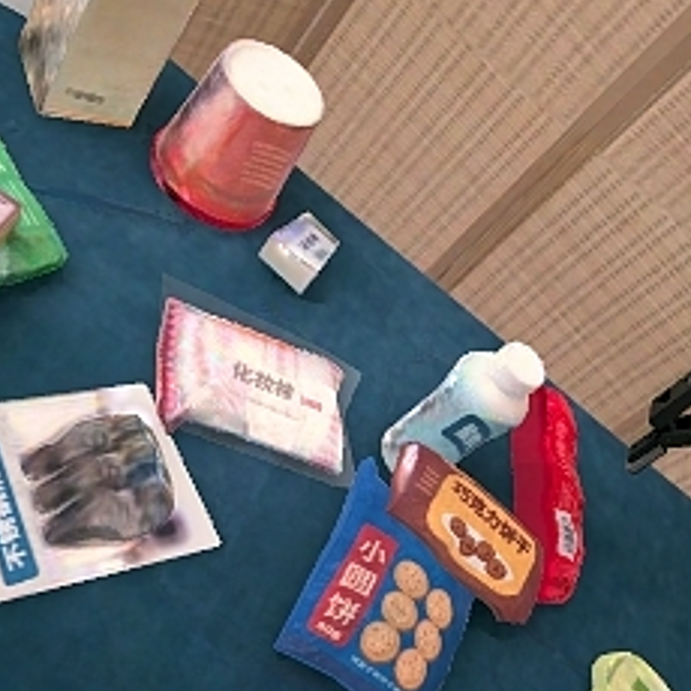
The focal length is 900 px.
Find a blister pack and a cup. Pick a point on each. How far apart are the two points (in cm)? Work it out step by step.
Blister pack: at (61, 482), depth ≈ 56.5 cm
Cup: at (211, 157), depth ≈ 73.1 cm
Difference in the image plane ≈ 24.8 cm
Depth difference = 73.1 − 56.5 = 16.6 cm
Distance = √(difference in the image plane² + depth difference²) = √(24.8² + 16.6²) = 29.8 cm
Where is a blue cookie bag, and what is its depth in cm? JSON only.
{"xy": [380, 638], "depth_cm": 62.8}
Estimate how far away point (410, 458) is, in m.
0.691
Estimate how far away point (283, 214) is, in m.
0.840
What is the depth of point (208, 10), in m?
1.606
